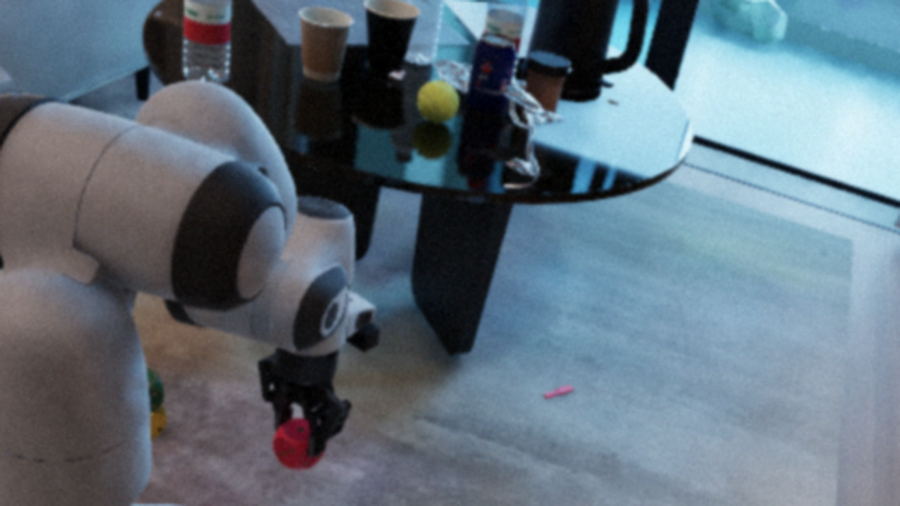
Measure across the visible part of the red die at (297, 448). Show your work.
Actual size ≈ 6.6 cm
Opposite edges: (282, 424), (309, 468)
Apparent size = √((309 − 282)² + (468 − 424)²) = 52 px
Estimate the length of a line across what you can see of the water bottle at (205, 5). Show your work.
Actual size ≈ 6.1 cm
Opposite edges: (184, 5), (230, 6)
Apparent size = √((230 − 184)² + (6 − 5)²) = 46 px
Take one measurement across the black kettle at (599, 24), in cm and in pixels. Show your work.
Actual size ≈ 18.5 cm
Opposite edges: (537, 13), (645, 33)
Apparent size = √((645 − 537)² + (33 − 13)²) = 110 px
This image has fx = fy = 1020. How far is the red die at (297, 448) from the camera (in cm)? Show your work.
Depth = focal length × actual size / apparent size = 1020 × 6.6 / 52 = 129.5 cm
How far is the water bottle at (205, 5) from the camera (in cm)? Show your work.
Depth = focal length × actual size / apparent size = 1020 × 6.1 / 46 = 135.3 cm
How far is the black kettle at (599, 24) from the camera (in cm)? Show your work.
Depth = focal length × actual size / apparent size = 1020 × 18.5 / 110 = 171.5 cm
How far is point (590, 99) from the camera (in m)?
1.768
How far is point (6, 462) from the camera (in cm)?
68.0
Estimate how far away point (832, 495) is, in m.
1.718
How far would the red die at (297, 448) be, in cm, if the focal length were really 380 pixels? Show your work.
Depth = focal length × actual size / apparent size = 380 × 6.6 / 52 = 48.2 cm
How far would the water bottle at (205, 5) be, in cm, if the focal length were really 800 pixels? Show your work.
Depth = focal length × actual size / apparent size = 800 × 6.1 / 46 = 106.1 cm
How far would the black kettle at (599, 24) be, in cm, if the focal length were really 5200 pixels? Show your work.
Depth = focal length × actual size / apparent size = 5200 × 18.5 / 110 = 874.5 cm
